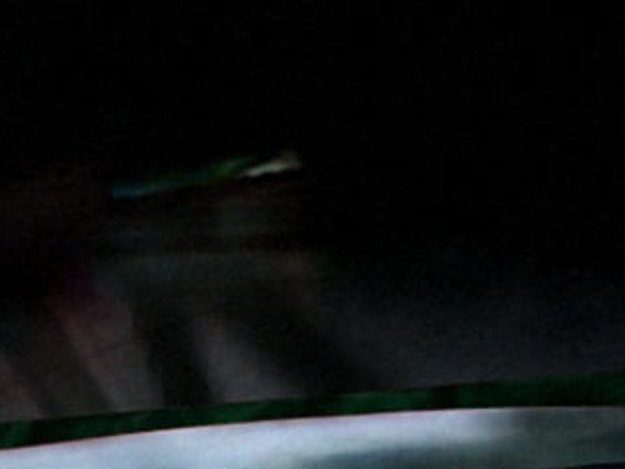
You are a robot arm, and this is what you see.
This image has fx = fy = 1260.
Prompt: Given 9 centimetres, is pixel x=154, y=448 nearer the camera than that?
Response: nope

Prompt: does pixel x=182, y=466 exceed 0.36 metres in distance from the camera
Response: nope

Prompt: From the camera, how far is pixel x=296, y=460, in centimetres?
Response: The camera is 14.9 centimetres from pixel x=296, y=460.

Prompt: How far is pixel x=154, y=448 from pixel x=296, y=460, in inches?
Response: Looks like 0.7 inches.

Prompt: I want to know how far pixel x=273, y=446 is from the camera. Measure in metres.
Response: Around 0.149 metres.

